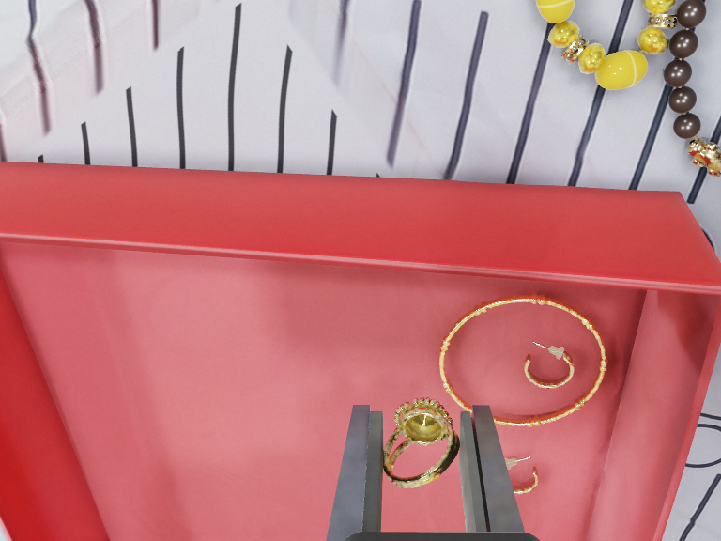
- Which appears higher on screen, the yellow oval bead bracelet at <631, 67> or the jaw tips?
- The yellow oval bead bracelet at <631, 67>
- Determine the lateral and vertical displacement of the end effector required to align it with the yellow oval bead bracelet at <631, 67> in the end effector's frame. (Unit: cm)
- 5.8 centimeters right and 7.4 centimeters up
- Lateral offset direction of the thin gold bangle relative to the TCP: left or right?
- Right
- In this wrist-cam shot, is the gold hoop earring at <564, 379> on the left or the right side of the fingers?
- Right
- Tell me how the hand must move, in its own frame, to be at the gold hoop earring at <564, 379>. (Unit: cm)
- 5.6 centimeters right, 4.2 centimeters down and 7.7 centimeters forward
